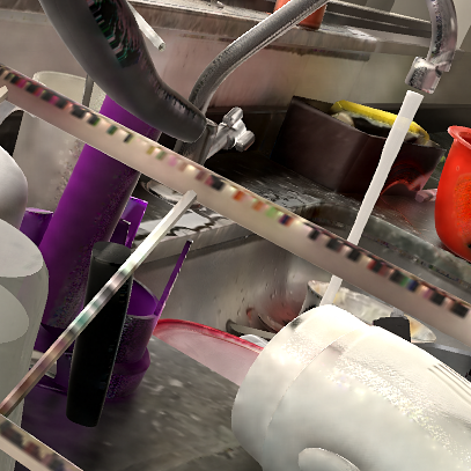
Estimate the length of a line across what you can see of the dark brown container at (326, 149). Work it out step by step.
Actual size ≈ 7.2 cm
Edge pixels: (311, 180), (341, 121)
Size in pixels = sqrt((341 - 311)^2 + (180 - 121)^2) = 66 px
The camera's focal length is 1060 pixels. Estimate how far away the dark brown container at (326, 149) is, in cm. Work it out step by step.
Depth = focal length * actual size / size in pixels = 1060 * 7.2 / 66 = 115.6 cm
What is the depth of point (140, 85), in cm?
26.4
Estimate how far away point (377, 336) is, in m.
0.472
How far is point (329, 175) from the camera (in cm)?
115.5
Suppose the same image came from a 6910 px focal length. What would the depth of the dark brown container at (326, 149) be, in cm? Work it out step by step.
Depth = focal length * actual size / size in pixels = 6910 * 7.2 / 66 = 753.8 cm
